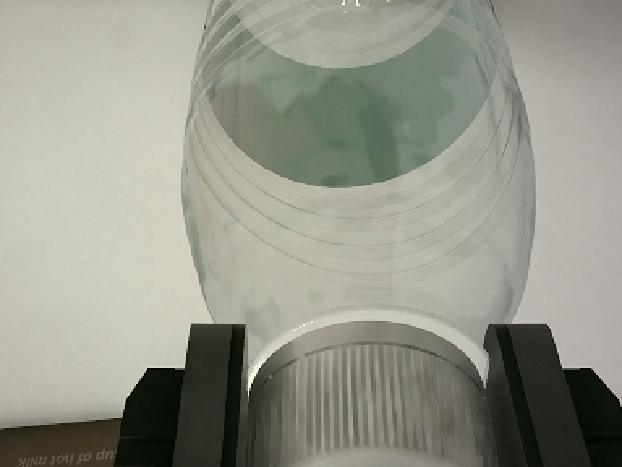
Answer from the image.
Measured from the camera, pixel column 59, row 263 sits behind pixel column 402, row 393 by 24.1 centimetres.
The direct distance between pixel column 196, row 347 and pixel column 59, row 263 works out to 24.6 centimetres.
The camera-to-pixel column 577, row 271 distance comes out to 35.1 centimetres.
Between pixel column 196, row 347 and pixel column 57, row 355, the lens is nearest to pixel column 196, row 347.
